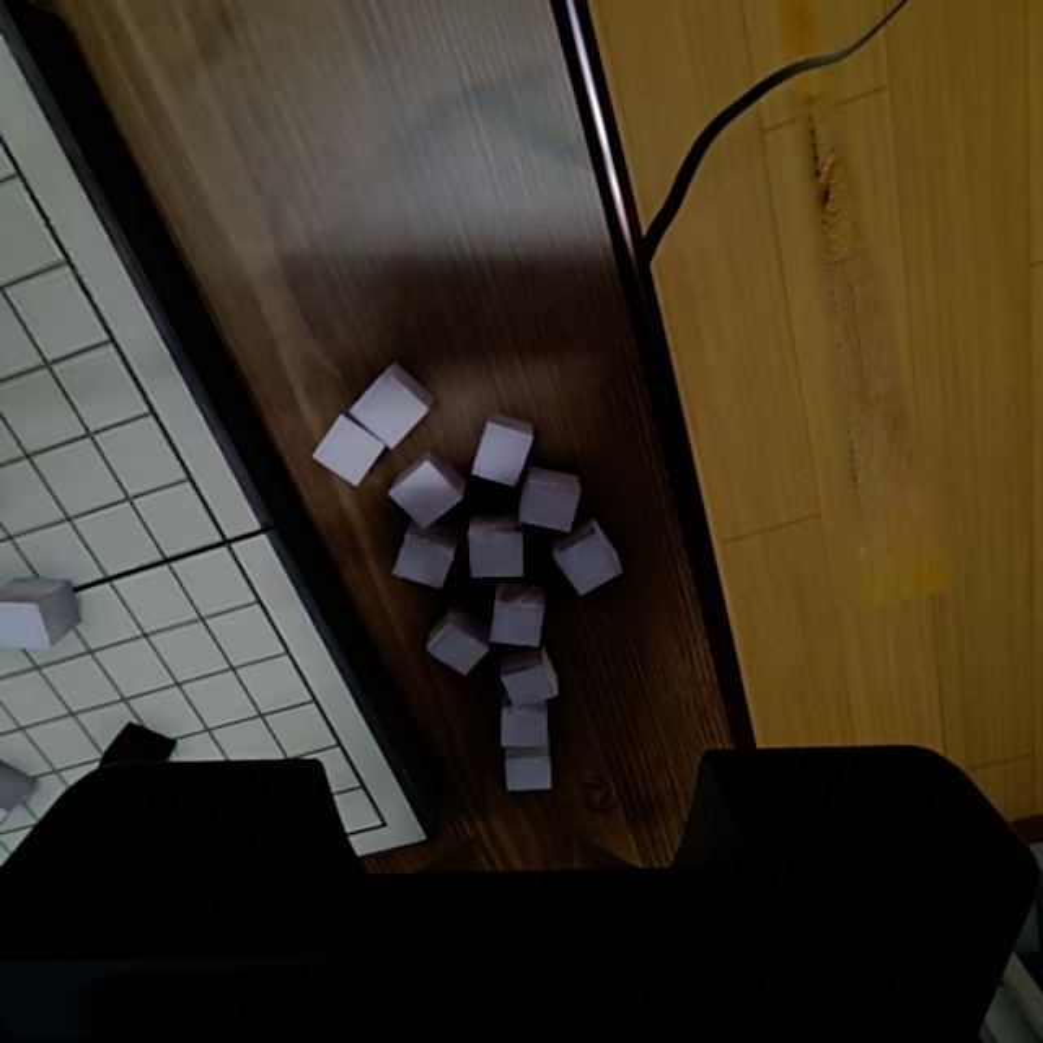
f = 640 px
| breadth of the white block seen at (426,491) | 0.014 m |
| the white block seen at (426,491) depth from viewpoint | 0.134 m |
